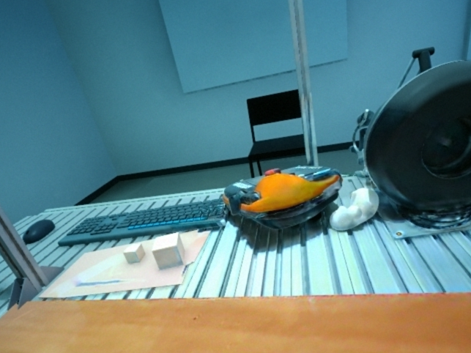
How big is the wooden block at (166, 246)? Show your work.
Physical span ≈ 6.6 cm
Endpoints: (164, 235), (172, 267)
Span in the image = √((172 - 164)² + (267 - 235)²) = 33 px
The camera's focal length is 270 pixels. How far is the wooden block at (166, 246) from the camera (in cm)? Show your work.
Depth = focal length · physical span / span in the image = 270 · 6.6 / 33 = 54.0 cm
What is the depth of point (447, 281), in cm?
38.3
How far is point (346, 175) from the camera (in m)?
0.766
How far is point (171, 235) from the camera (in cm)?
55.4
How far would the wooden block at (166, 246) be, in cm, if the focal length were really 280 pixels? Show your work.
Depth = focal length · physical span / span in the image = 280 · 6.6 / 33 = 56.0 cm
